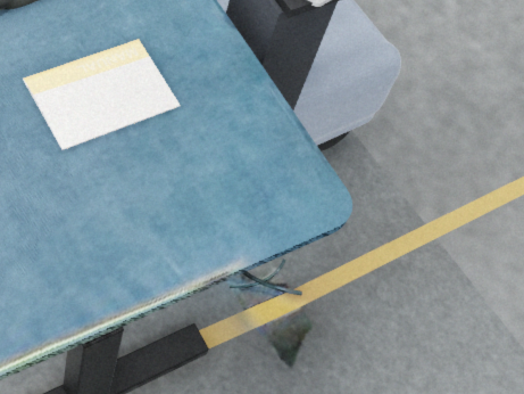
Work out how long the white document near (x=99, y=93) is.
about 0.21 meters
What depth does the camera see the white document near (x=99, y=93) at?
about 1.54 meters
